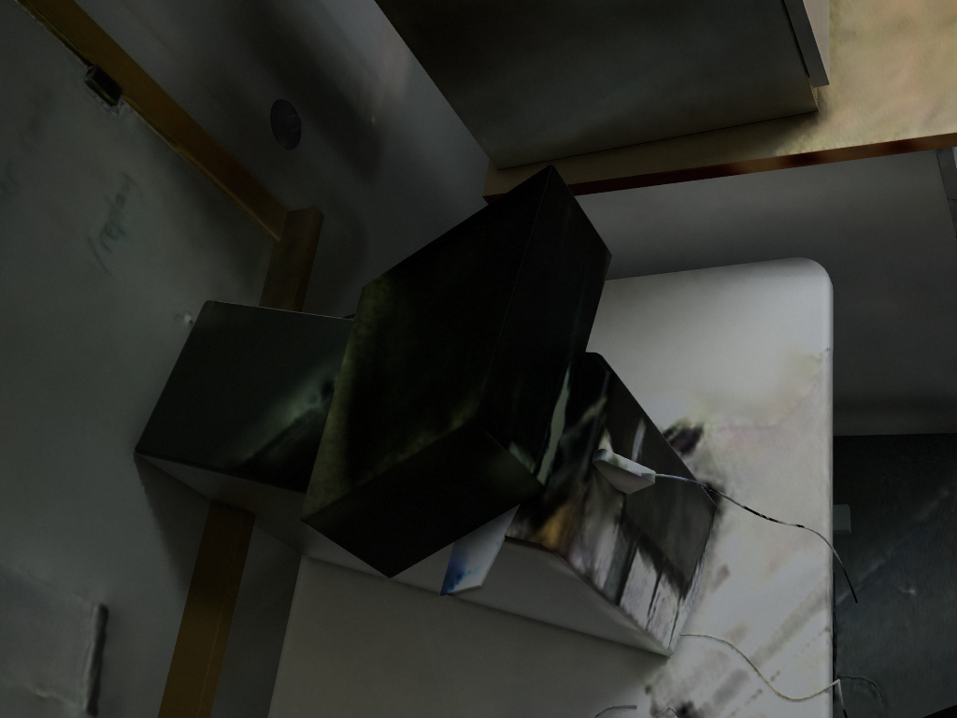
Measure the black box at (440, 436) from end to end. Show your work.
Real span ≈ 39.6 cm
Edges: (403, 571), (510, 189)
Apparent span = sqrt((510 - 403)^2 + (571 - 189)^2) = 397 px
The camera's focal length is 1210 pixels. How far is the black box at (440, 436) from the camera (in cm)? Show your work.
Distance from the camera = focal length * real span / apparent span = 1210 * 39.6 / 397 = 120.7 cm
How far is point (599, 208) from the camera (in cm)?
172.7
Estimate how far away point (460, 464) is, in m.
1.122
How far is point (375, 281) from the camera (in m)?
1.207
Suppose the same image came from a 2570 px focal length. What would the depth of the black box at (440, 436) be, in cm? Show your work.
Distance from the camera = focal length * real span / apparent span = 2570 * 39.6 / 397 = 256.4 cm
